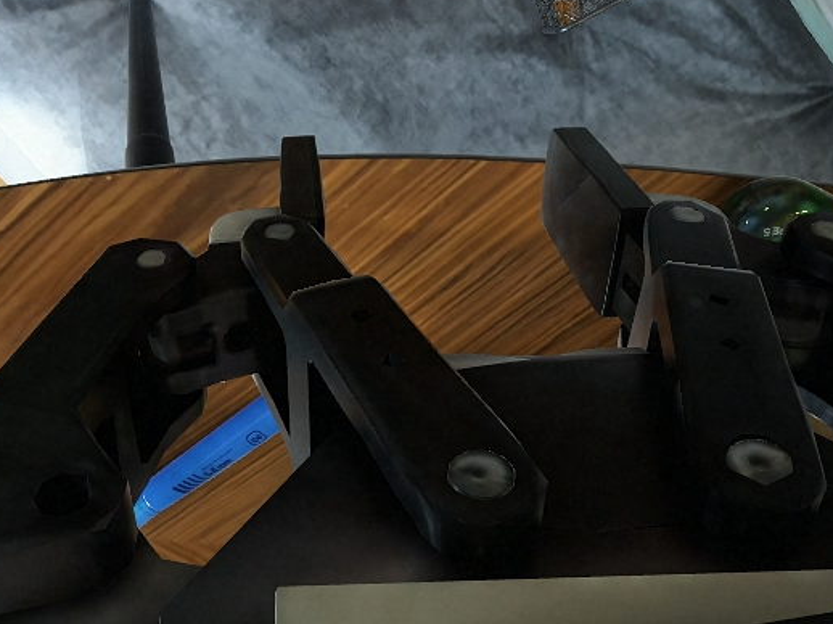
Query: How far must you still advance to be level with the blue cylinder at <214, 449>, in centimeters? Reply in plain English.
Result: Along the gripper's pointing direction, the blue cylinder at <214, 449> lies ahead of the fingertips by 12.6 centimeters.
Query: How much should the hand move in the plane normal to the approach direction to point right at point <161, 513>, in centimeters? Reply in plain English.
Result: The sideways and vertical offset from the gripper's axis to point <161, 513> is 9.4 centimeters to the left and 25.0 centimeters down.
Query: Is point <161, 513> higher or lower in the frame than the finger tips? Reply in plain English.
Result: In the frame, point <161, 513> appears lower than the finger tips.
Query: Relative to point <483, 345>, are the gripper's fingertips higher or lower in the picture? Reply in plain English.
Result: In the picture, the gripper's fingertips appear higher than point <483, 345>.
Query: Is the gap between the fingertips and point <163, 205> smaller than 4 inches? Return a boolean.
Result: False
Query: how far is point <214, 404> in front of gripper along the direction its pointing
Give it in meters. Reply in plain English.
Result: The fingertips would draw even with point <214, 404> after a forward move of 0.142 meters.
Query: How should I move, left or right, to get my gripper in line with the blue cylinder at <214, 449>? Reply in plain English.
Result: Horizontally, the blue cylinder at <214, 449> is offset from the gripper to the left.
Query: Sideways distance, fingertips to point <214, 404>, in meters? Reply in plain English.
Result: The left/right displacement of point <214, 404> relative to the tool tip is 0.063 meters to the left.
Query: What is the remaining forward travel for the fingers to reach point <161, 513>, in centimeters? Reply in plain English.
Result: Along the tool axis, point <161, 513> sits beyond the tool tip by 14.0 centimeters.
